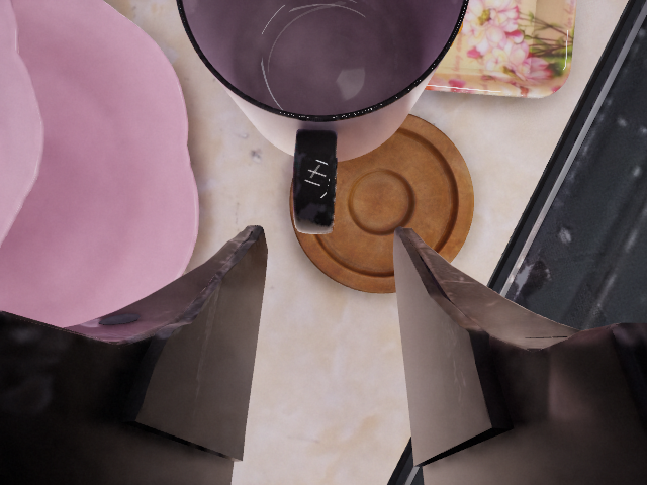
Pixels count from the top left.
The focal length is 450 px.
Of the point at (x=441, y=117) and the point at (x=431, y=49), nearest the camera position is the point at (x=431, y=49).
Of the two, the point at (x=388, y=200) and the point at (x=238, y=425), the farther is the point at (x=388, y=200).
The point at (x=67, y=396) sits 5 cm from the camera.
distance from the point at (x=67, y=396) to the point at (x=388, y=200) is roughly 25 cm
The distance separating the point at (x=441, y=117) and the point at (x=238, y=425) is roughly 23 cm.
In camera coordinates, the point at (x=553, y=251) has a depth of 28 cm.
